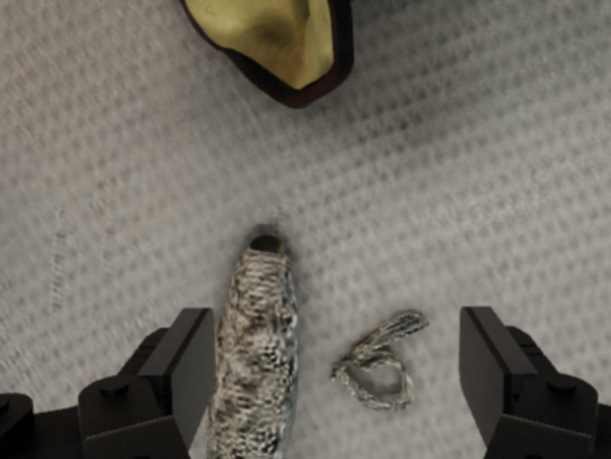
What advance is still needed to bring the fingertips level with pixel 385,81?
15.9 cm
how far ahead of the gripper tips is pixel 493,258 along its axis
15.9 cm
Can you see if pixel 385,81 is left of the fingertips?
No
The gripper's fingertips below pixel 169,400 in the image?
No
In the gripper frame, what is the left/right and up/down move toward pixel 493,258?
Right: 8.3 cm, then down: 2.6 cm
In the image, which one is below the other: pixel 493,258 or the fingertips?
The fingertips
